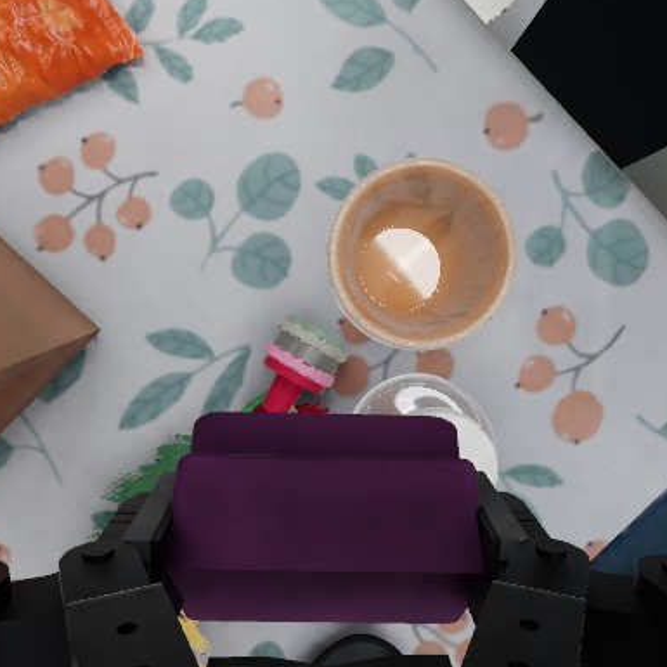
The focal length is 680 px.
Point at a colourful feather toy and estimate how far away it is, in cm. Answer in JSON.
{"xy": [304, 362], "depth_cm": 32.2}
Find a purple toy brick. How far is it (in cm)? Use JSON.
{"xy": [271, 491], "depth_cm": 13.0}
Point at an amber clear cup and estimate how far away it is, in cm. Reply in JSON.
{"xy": [406, 238], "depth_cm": 33.9}
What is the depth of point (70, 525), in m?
0.364
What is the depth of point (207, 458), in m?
0.134
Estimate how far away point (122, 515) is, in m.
0.136
